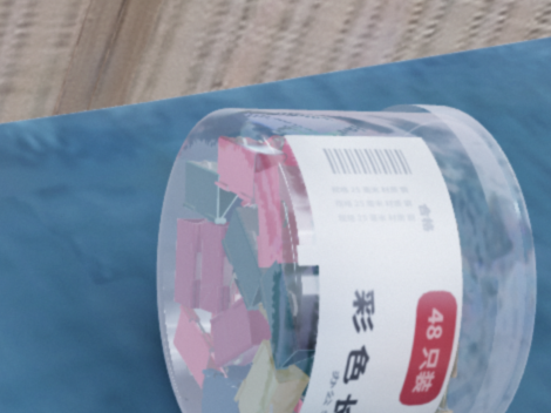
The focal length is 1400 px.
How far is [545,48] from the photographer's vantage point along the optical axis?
2.098 ft

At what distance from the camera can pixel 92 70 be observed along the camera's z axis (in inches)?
51.74

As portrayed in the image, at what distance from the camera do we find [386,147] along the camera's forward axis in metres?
0.37

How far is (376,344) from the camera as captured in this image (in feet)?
1.16

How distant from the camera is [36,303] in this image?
42.3 centimetres

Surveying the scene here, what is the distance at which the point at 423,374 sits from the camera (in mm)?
363

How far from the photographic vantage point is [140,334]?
1.405 ft

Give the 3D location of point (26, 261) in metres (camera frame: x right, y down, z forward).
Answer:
(-0.077, 0.017, 0.433)

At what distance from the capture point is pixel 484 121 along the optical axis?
0.58m

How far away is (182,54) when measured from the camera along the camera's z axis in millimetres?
1325
